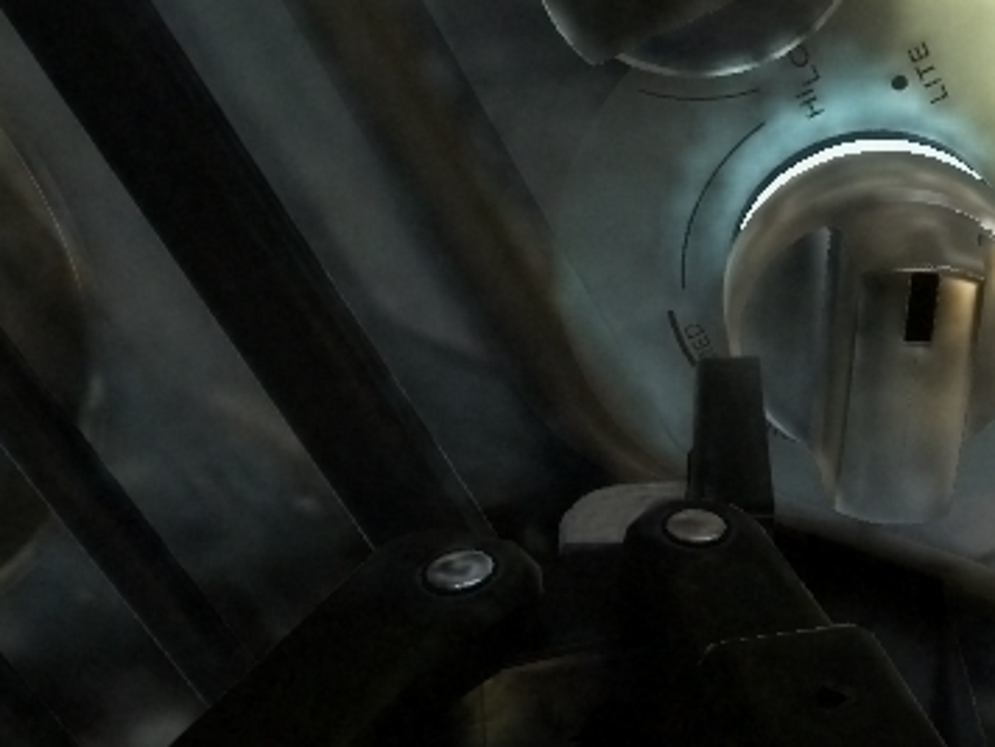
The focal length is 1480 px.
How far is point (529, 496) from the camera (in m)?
0.279
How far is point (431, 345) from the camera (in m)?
0.266
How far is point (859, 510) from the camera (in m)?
0.188
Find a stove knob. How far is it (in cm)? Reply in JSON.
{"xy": [859, 376], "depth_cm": 18.0}
